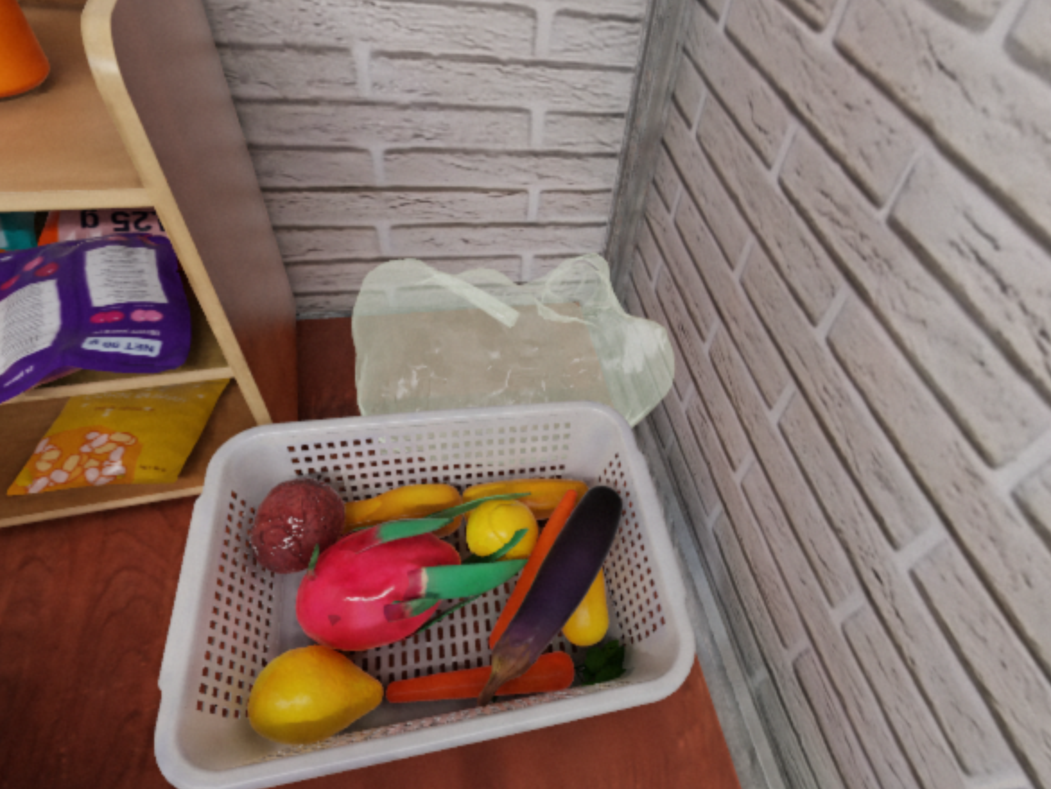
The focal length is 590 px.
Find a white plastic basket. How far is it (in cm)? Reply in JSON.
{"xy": [205, 739], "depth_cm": 37.5}
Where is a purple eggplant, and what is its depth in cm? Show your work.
Pixel: (592, 535)
Endpoints: (503, 684), (615, 489)
Apparent span = sqrt((615 - 503)^2 + (684 - 489)^2) = 225 px
Physical span: about 17.6 cm
Distance from the camera = focal length * physical span / apparent span = 590 * 17.6 / 225 = 46.2 cm
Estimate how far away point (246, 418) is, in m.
0.594
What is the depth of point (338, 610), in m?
0.436
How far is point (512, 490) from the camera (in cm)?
56.2
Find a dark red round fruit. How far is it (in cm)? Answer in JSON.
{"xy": [312, 504], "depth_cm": 47.6}
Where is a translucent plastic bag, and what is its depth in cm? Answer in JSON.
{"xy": [528, 350], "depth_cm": 58.3}
